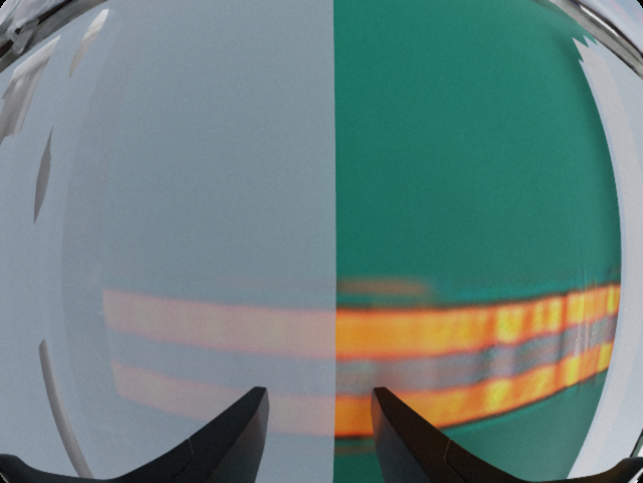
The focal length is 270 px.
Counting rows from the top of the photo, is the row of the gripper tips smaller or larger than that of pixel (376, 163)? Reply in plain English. The row number is larger for the gripper tips.
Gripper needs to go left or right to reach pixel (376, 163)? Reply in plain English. Pixel (376, 163)? right.
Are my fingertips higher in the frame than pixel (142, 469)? Yes.
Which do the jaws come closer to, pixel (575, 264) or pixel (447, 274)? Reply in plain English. Pixel (447, 274) is closer.
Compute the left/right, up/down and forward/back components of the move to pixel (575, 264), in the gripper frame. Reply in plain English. You'd move 12.7 cm right, 3.9 cm up and 1.9 cm forward.
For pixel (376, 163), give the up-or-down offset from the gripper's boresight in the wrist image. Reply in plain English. That's 7.9 cm up, gripper frame.
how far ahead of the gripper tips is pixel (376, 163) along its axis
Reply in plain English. Pixel (376, 163) is 2.7 cm ahead.
